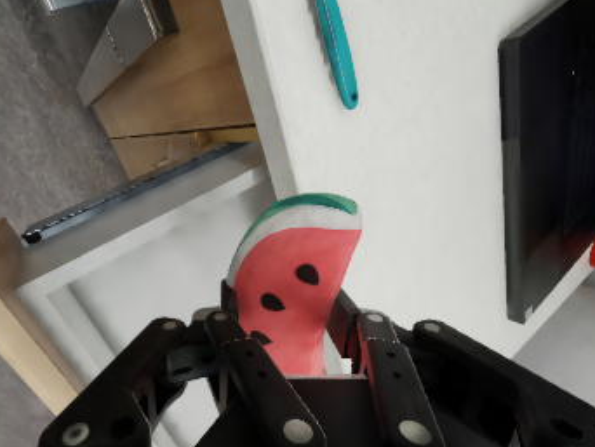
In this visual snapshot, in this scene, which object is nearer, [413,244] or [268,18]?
[268,18]

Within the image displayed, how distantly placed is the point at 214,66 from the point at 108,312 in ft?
0.84

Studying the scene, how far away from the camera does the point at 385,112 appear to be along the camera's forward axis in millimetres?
259

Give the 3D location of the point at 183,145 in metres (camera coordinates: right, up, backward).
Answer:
(-0.156, 0.097, -0.395)

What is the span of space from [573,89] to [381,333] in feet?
1.32

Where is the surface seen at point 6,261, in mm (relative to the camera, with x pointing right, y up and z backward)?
(-207, -27, -184)

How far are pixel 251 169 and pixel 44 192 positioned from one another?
2.744 feet

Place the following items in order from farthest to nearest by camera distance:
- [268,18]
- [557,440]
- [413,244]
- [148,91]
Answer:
[148,91] → [413,244] → [268,18] → [557,440]

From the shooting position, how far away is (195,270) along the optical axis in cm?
35.4

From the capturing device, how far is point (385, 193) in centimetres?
28.0

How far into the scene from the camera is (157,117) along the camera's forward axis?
1.394ft

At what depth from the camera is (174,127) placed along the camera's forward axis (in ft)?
1.29

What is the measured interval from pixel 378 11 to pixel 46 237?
30.5 centimetres

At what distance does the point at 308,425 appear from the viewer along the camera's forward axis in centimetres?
7.0

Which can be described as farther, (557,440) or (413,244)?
(413,244)

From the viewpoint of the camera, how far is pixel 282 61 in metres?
0.19

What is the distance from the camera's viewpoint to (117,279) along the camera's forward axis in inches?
11.65

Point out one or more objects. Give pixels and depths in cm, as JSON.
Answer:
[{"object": "oven door", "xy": [72, 4], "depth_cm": 32.9}]
